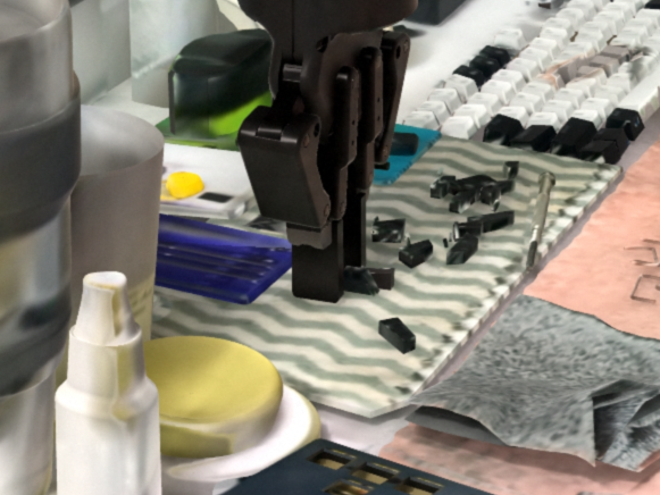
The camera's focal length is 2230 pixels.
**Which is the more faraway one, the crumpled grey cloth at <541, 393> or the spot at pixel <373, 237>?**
spot at pixel <373, 237>

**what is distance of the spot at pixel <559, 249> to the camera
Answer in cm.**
103.0

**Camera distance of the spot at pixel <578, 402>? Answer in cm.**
84.5

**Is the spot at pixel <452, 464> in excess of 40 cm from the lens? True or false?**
true

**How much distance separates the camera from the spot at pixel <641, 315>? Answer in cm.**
96.2

